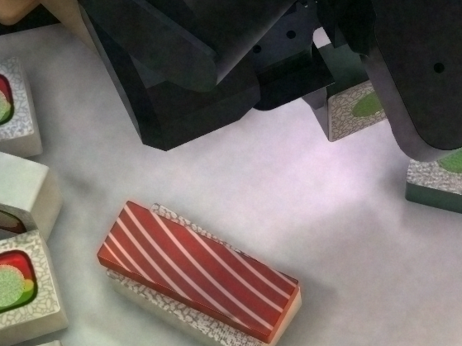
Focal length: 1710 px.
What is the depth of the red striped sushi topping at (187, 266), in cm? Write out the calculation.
Real size: about 7.7 cm
Edge pixels: (110, 230), (286, 313)
Apparent size = sqrt((286 - 110)^2 + (313 - 230)^2) = 195 px
Depth = focal length * real size / apparent size = 1710 * 7.7 / 195 = 67.5 cm
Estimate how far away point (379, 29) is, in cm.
49.9
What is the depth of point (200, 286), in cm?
65.9
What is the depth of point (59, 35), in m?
0.740
